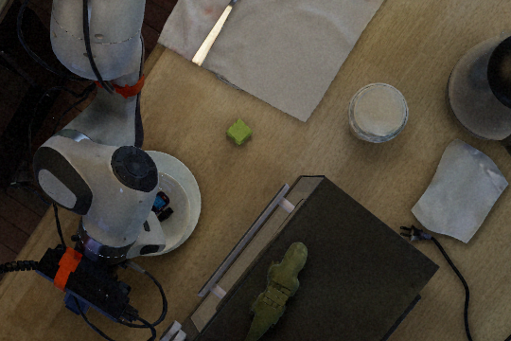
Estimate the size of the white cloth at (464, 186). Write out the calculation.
Physical span ≈ 14.6 cm
Endpoints: (438, 232), (484, 153)
Apparent span = sqrt((484 - 438)^2 + (232 - 153)^2) = 91 px
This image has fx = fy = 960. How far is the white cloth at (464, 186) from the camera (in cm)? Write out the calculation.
Depth = focal length * physical span / apparent span = 960 * 14.6 / 91 = 154.0 cm
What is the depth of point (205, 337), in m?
1.362
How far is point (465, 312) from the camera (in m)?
1.512
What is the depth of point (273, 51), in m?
1.568
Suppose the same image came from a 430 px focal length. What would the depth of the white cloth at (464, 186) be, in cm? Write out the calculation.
Depth = focal length * physical span / apparent span = 430 * 14.6 / 91 = 69.0 cm
